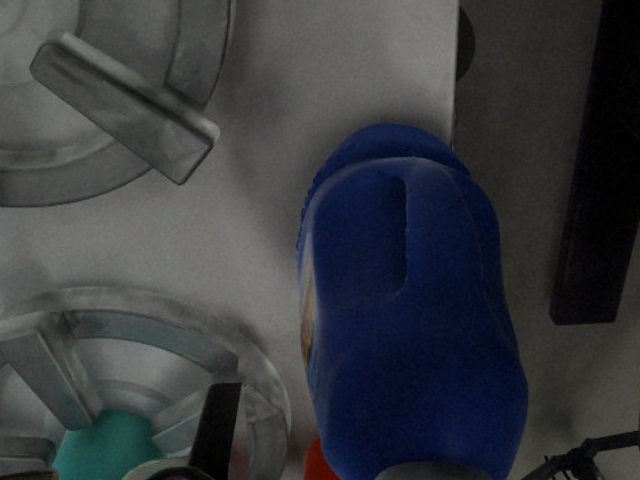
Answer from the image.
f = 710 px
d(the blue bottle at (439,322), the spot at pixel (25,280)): 15.9cm.
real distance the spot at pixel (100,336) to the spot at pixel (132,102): 9.6cm.
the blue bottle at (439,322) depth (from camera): 13.9cm.
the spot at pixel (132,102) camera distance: 17.8cm.
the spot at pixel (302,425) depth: 28.3cm.
